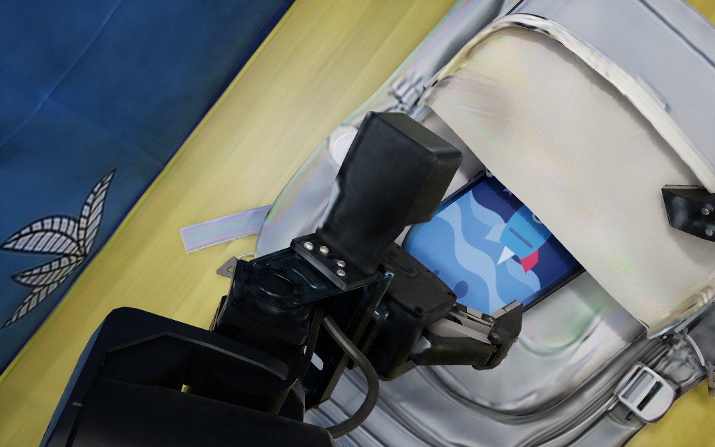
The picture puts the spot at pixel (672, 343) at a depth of 0.615 meters.
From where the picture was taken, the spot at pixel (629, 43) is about 0.575 meters away.
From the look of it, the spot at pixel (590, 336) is 0.623 meters from the camera.
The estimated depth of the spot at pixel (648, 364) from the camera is 0.618 meters.
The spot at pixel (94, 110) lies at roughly 0.556 meters from the camera.
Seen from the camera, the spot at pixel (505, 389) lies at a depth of 0.624 meters.
